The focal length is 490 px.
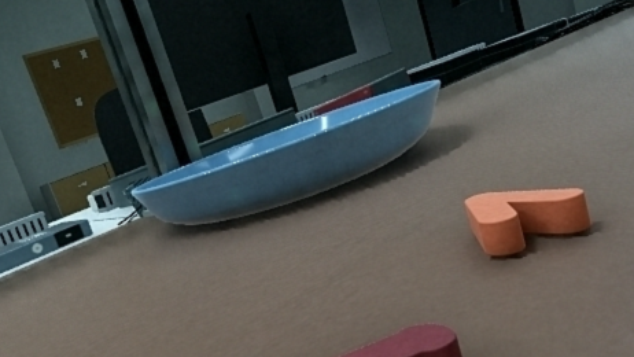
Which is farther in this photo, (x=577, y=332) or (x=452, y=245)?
(x=452, y=245)

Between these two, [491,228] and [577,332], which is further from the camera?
[491,228]

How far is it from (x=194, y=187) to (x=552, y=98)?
217 mm

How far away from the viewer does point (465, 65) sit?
0.967 m

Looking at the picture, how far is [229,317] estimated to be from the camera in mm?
132

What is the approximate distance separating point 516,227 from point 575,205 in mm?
13

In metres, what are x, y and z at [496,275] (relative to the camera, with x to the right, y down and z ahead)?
(0.035, 0.022, 0.120)

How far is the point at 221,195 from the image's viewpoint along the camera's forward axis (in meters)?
0.250

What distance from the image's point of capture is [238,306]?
139mm

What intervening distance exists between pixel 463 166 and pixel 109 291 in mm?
159

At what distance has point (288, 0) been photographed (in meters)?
1.337

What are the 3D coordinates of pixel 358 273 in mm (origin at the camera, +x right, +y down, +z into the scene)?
(9, 27, 141)

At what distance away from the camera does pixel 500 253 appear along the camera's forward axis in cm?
12.6

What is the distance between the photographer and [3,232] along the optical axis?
650mm

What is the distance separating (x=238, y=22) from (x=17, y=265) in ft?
2.977

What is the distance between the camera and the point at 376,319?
0.111 metres
